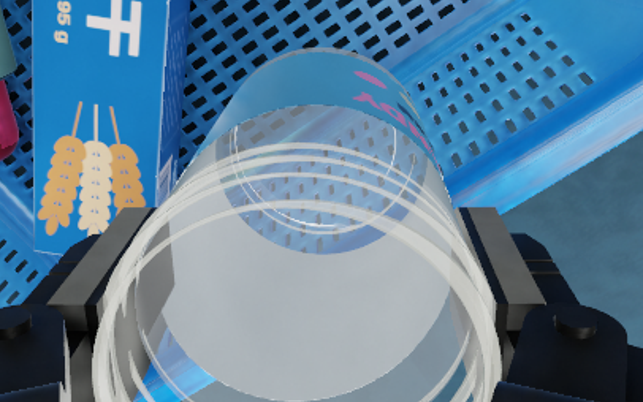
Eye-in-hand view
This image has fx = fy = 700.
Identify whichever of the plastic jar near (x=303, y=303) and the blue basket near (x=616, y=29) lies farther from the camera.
blue basket
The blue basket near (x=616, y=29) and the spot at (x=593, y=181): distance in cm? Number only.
11.7
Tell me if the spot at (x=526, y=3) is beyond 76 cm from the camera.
No.
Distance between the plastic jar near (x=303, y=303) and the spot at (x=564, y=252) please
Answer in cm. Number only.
29.0
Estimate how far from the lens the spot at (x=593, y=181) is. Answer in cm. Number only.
35.1
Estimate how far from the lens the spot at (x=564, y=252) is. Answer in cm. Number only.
36.7
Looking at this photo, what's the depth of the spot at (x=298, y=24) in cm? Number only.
31.9
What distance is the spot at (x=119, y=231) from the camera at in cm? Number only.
11.5
